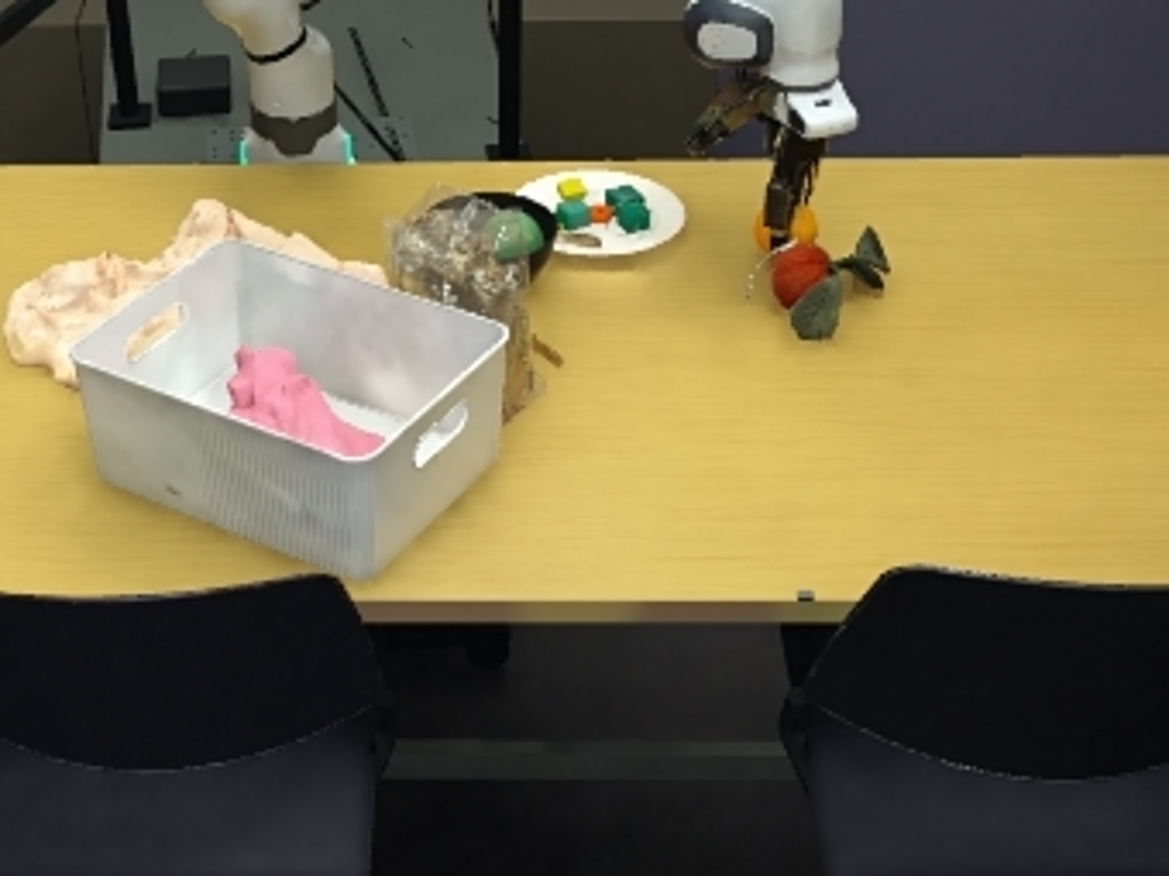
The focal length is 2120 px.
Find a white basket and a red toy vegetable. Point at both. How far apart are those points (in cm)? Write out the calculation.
White basket: pixel (225, 293), depth ≈ 239.0 cm
Red toy vegetable: pixel (799, 269), depth ≈ 247.0 cm
Gap across the image ≈ 66.4 cm
Depth gap = 247.0 - 239.0 = 8.0 cm
Total distance = sqrt(gap across the image^2 + depth gap^2) = sqrt(66.4^2 + 8.0^2) = 66.9 cm
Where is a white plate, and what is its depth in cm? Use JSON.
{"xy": [661, 228], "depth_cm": 265.6}
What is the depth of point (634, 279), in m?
2.586
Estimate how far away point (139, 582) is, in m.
2.142
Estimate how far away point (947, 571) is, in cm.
186.5
